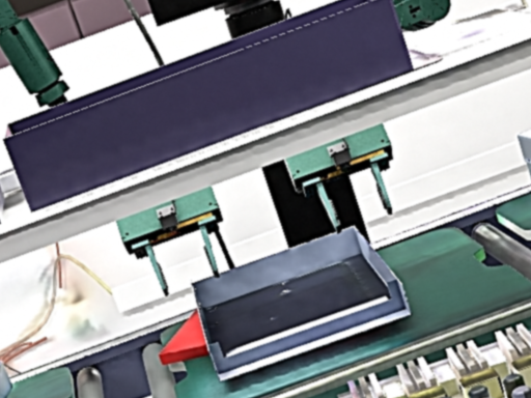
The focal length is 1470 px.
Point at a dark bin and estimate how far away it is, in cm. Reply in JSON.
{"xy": [249, 74], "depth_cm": 161.6}
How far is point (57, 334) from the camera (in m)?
3.80
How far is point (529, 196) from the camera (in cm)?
232.5
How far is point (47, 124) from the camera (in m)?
1.61
